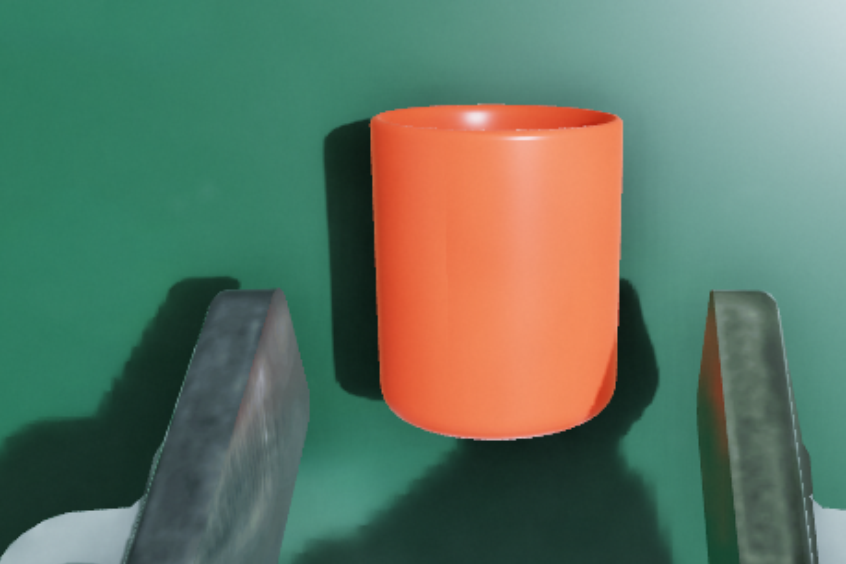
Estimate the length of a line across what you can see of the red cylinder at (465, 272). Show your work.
Real size ≈ 2.8 cm
Endpoints: (376, 272), (618, 272)
Apparent size = 618 − 376 = 242 px
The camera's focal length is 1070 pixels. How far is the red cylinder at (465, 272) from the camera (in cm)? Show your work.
Distance = focal length × real size / apparent size = 1070 × 2.8 / 242 = 12.4 cm
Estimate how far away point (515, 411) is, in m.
0.119
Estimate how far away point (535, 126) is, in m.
0.138
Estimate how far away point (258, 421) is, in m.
0.109
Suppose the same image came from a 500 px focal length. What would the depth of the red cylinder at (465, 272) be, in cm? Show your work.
Distance = focal length × real size / apparent size = 500 × 2.8 / 242 = 5.8 cm
